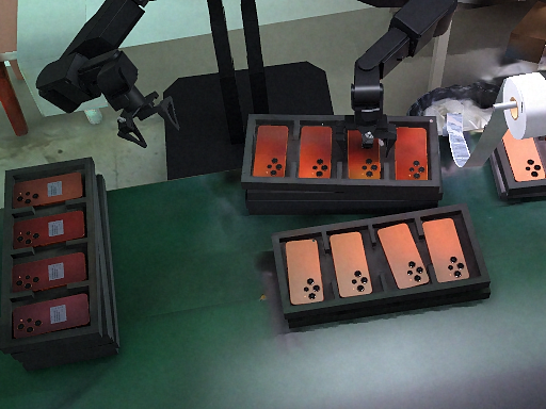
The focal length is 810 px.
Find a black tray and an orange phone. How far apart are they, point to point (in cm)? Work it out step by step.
Black tray: at (468, 236), depth ≈ 194.1 cm
Orange phone: at (316, 162), depth ≈ 202.0 cm
Gap across the image ≈ 40.7 cm
Depth gap = 202.0 - 194.1 = 7.9 cm
Total distance = √(gap across the image² + depth gap²) = √(40.7² + 7.9²) = 41.5 cm
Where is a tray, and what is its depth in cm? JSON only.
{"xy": [271, 202], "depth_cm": 203.8}
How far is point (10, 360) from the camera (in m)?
1.921
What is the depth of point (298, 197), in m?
2.016
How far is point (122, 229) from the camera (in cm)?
209.6
